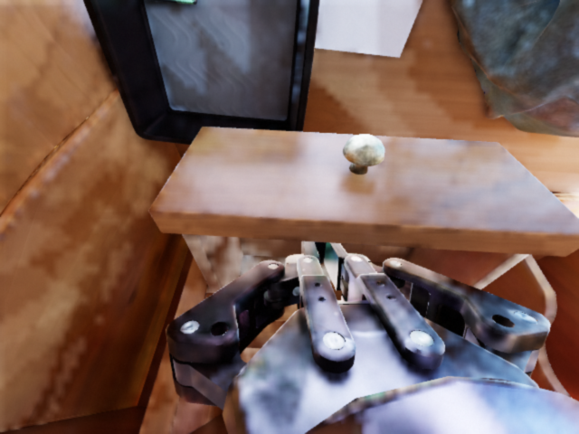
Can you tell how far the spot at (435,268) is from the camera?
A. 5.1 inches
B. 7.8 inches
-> B
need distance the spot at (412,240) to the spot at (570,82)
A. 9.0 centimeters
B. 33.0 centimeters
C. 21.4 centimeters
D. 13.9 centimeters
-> C
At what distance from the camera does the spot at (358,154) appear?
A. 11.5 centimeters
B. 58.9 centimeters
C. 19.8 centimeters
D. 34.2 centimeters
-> A
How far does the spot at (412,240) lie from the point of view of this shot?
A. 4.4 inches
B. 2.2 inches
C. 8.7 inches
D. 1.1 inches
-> A
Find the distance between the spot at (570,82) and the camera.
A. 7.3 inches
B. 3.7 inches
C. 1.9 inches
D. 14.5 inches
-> A
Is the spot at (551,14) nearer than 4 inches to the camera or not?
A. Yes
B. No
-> B
